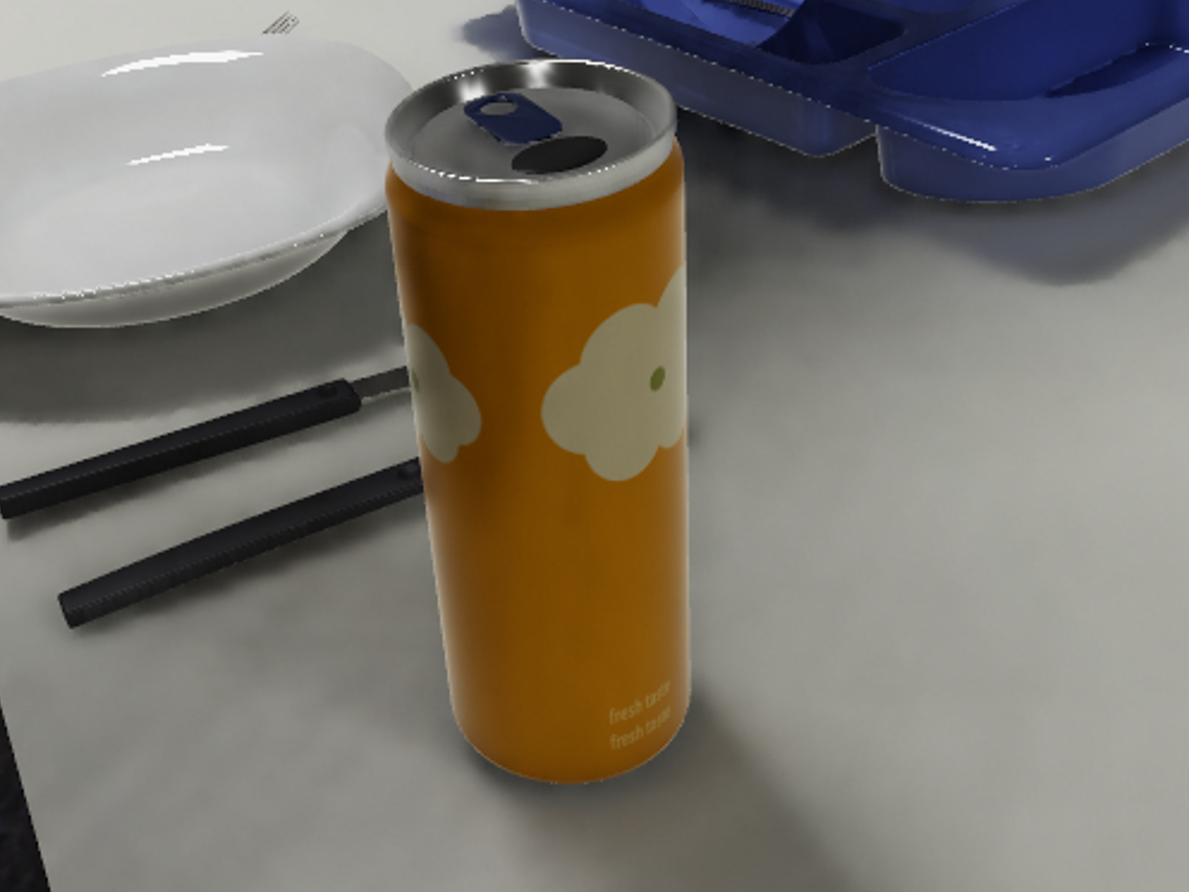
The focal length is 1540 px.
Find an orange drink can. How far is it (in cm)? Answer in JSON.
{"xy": [553, 283], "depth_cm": 27.8}
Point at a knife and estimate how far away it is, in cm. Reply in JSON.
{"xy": [39, 493], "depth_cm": 45.4}
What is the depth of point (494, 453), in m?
0.302
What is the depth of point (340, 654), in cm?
39.8
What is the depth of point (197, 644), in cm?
40.7
